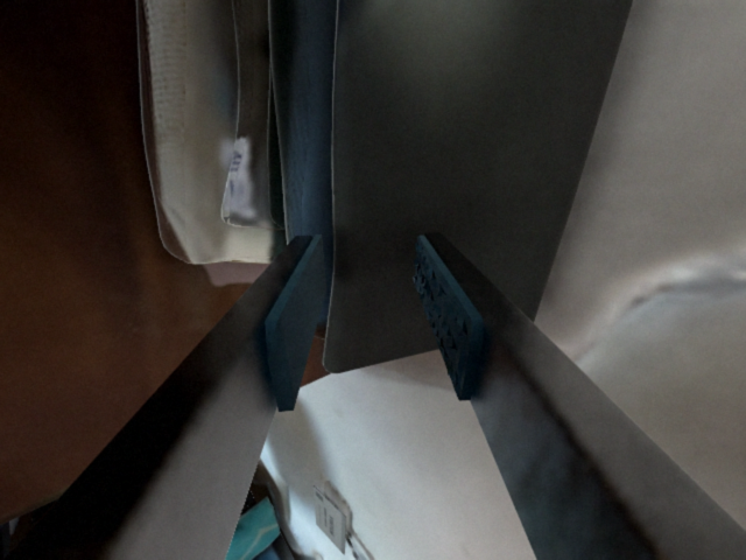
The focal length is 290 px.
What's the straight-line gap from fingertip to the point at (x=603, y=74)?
Around 150 mm, I'd say.
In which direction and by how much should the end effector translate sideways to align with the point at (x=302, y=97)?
About 23 mm left, I think.
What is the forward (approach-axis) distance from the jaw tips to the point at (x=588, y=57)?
About 64 mm.
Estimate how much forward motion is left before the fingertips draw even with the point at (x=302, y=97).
It's 27 mm.
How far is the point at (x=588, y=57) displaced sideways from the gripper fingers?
From here, 100 mm right.
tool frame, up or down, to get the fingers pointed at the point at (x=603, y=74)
Move the gripper up.
